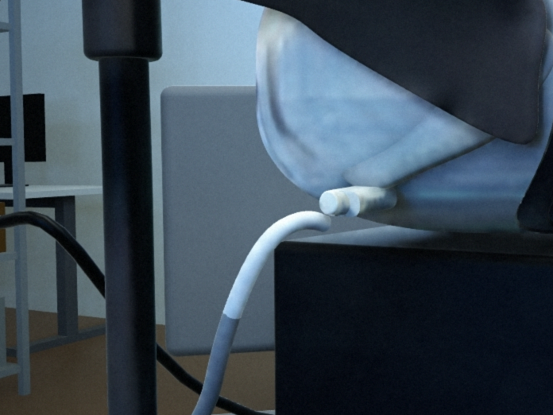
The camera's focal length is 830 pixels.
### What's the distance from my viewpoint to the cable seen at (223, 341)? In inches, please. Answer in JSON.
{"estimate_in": 7.4}

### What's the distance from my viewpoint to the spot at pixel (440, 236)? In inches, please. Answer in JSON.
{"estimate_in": 11.0}

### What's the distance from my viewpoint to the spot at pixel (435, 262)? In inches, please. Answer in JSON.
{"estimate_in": 9.3}

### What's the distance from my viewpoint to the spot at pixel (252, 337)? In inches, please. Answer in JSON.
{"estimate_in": 51.7}

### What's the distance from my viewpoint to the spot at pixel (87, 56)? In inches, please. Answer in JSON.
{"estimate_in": 9.9}

